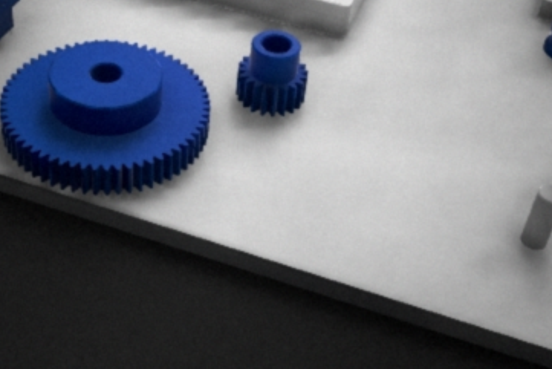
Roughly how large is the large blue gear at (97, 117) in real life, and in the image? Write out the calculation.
Real size ≈ 6.1 cm
Endpoints: (0, 117), (209, 117)
Size in pixels = 209 − 0 = 209 px
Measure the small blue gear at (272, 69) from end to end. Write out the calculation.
Real size ≈ 2.6 cm
Endpoints: (267, 111), (278, 30)
Size in pixels = √((278 − 267)² + (111 − 30)²) = 82 px
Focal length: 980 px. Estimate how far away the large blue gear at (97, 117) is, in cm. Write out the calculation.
Depth = focal length × real size ÷ size in pixels = 980 × 6.1 ÷ 209 = 28.6 cm
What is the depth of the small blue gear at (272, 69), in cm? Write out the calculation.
Depth = focal length × real size ÷ size in pixels = 980 × 2.6 ÷ 82 = 31.1 cm
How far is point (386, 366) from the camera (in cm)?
25.3
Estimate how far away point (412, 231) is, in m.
0.280
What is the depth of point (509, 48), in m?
0.356
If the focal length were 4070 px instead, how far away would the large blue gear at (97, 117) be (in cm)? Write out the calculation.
Depth = focal length × real size ÷ size in pixels = 4070 × 6.1 ÷ 209 = 118.8 cm
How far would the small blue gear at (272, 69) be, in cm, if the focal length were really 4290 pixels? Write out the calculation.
Depth = focal length × real size ÷ size in pixels = 4290 × 2.6 ÷ 82 = 136.0 cm
